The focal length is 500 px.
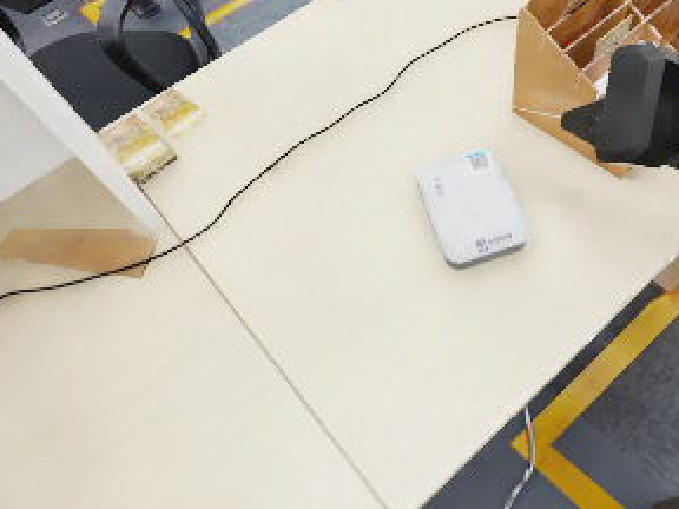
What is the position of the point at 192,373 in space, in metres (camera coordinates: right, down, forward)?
(-0.130, 0.115, 0.490)

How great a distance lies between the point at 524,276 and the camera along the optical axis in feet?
1.507

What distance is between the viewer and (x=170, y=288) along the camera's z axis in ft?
1.793

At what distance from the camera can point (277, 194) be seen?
22.90 inches

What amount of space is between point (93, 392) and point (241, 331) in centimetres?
14.7

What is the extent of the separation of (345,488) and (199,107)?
0.505 meters

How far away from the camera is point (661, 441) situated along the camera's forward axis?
3.169 ft

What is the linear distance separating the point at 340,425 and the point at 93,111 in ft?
3.317

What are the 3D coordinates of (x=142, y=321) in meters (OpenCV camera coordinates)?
(-0.189, 0.071, 0.533)

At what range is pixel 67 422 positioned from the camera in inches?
19.43

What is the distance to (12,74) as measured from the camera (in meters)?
0.419

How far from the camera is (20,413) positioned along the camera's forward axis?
0.510 metres

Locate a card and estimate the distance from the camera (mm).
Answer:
(178, 123), 675 mm

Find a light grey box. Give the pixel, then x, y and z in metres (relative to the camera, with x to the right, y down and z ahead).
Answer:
(479, 210), at (0.144, -0.041, 0.478)

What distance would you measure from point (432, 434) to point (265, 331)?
7.40 inches

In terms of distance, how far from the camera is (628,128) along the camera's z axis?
0.810 feet
